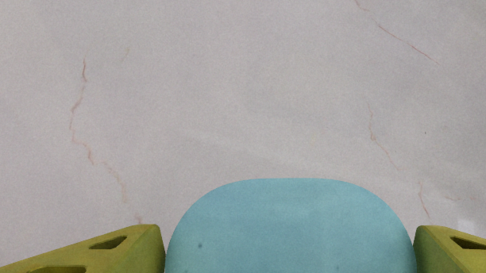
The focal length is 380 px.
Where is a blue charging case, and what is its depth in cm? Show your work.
Location: (306, 267)
Edges: (165, 262), (415, 262)
Apparent size = 415 − 165 = 250 px
True size ≈ 5.9 cm
Depth = focal length × true size / apparent size = 380 × 5.9 / 250 = 9.0 cm
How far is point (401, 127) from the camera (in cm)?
28.5
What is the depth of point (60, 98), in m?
0.268
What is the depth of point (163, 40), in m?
0.307
